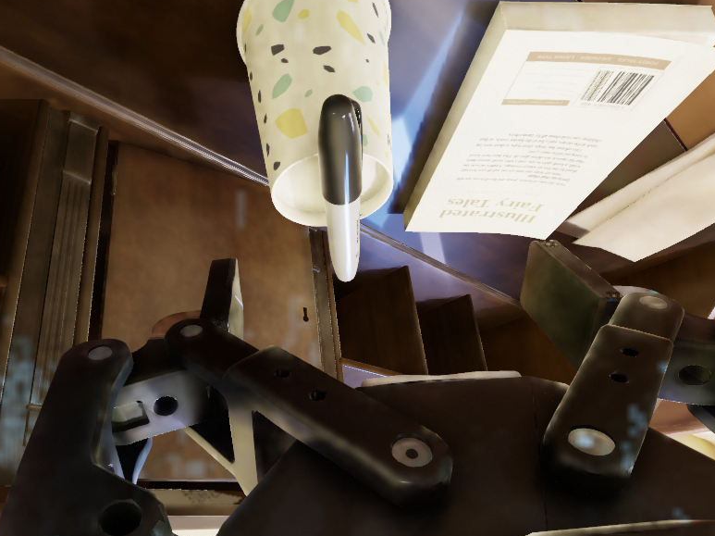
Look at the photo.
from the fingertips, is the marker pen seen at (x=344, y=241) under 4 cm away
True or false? false
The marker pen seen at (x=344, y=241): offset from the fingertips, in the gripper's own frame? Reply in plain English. You'd move 0.3 cm right, 3.1 cm down and 9.2 cm forward.
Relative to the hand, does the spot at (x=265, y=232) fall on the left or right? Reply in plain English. Confirmed: left.
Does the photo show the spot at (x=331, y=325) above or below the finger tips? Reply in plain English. The spot at (x=331, y=325) appears below the finger tips in the photo.
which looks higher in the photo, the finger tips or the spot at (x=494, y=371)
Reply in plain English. The finger tips are higher in the photo.
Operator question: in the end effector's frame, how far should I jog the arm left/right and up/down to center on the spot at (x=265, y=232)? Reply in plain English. Aligning the claw with the spot at (x=265, y=232) in the gripper frame takes 3.8 cm left and 7.6 cm down.
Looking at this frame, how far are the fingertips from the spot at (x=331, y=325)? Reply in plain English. Estimated at 27.4 cm.
